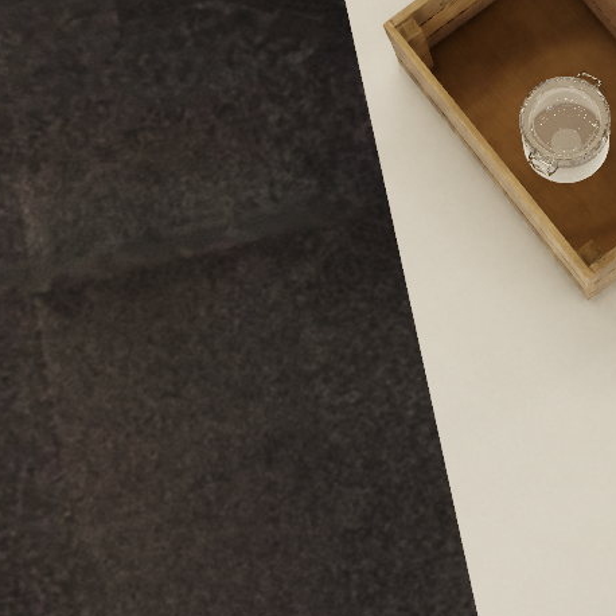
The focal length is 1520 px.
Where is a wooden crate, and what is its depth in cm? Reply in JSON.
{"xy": [456, 41], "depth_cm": 176.8}
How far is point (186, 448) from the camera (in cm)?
246.9
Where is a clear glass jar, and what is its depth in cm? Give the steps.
Location: (581, 125)
Opposite edges: (521, 139), (610, 119)
Apparent size = sqrt((610 - 521)**2 + (139 - 119)**2) = 91 px
Real size ~ 9.6 cm
Depth = focal length * real size / apparent size = 1520 * 9.6 / 91 = 160.4 cm
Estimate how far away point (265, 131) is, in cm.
256.5
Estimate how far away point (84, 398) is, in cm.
251.6
